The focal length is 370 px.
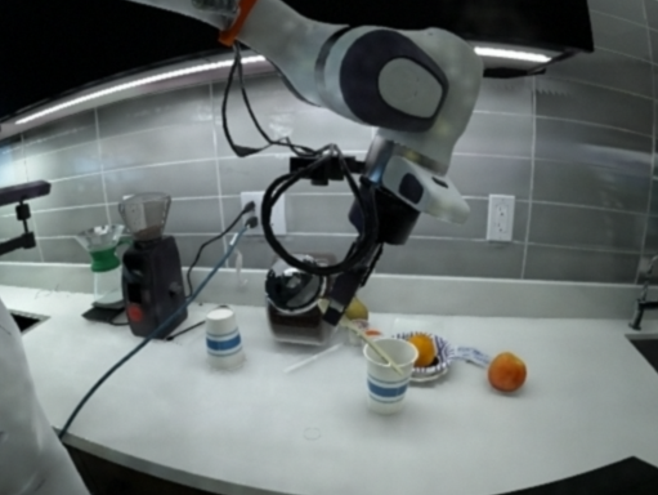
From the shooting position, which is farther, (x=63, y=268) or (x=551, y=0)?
(x=63, y=268)

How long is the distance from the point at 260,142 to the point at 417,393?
0.683 m

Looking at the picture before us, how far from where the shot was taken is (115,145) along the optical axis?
3.153 feet

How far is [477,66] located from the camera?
0.330m

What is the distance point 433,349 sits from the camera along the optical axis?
705mm

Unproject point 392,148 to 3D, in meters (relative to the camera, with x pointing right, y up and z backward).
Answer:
(0.065, 0.098, -0.365)

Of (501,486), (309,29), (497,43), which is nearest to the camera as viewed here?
(309,29)

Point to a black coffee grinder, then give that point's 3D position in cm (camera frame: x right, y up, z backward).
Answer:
[161, 268], at (-39.0, -4.7, -81.2)

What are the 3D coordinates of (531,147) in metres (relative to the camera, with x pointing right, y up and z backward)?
(0.503, 0.249, -0.818)

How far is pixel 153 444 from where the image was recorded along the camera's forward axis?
1.621 ft

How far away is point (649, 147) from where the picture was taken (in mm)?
749

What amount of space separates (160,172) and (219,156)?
0.192 metres

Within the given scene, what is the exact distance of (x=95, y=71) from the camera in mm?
564

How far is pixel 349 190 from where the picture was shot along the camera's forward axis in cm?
91.5

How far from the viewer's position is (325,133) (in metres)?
0.884

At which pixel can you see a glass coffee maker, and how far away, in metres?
[98, 246], 0.903 metres

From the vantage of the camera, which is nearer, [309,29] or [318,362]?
[309,29]

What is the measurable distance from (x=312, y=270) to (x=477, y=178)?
2.396 feet

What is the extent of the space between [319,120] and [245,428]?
2.281 ft
